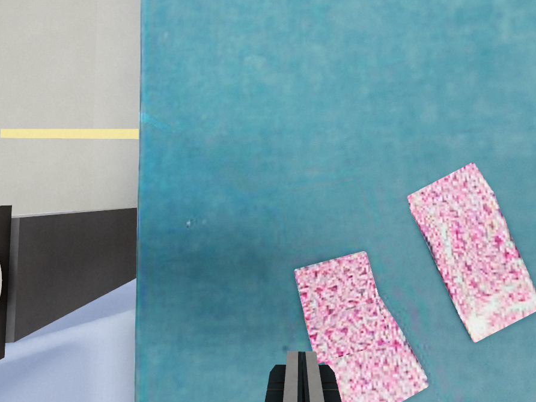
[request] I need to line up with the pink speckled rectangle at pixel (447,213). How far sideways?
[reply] Roughly 6.9 inches to the right.
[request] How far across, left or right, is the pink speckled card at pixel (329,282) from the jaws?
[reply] Approximately 1.4 inches to the right.
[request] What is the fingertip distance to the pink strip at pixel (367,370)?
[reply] About 8.9 inches from the pink strip at pixel (367,370).
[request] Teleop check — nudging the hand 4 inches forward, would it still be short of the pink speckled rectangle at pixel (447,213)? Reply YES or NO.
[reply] YES
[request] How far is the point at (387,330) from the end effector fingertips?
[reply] 8.6 inches, roughly.
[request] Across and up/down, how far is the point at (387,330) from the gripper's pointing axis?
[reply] To line the gripper up with the point at (387,330) in its own frame, it should move 4.0 inches to the right and 2.7 inches down.
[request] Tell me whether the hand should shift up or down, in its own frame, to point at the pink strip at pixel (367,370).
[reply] In the end effector's frame, pointing straight at the pink strip at pixel (367,370) requires the gripper to move down.
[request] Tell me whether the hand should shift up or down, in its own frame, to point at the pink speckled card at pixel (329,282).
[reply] In the gripper frame, pointing straight at the pink speckled card at pixel (329,282) requires the gripper to move down.
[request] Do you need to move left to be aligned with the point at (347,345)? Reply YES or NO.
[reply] NO
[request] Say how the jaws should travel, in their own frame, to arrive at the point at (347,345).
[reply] Using the gripper's own axes, the move from the fingertips to the point at (347,345) is 2.1 inches to the right, 3.3 inches down and 7.1 inches forward.
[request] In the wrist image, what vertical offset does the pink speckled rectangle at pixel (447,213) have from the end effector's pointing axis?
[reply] Looks like 2.4 inches up.
